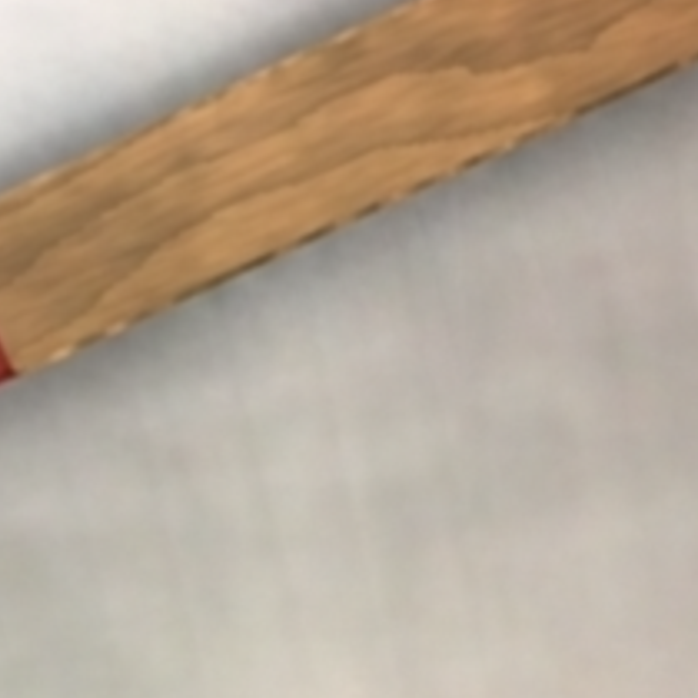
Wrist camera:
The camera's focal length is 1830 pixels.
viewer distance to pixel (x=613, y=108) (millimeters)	194
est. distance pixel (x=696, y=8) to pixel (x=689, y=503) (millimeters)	56
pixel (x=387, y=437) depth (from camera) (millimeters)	198
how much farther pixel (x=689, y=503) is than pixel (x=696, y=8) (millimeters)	29
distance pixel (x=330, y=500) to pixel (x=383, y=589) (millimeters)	12
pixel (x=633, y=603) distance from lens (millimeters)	199
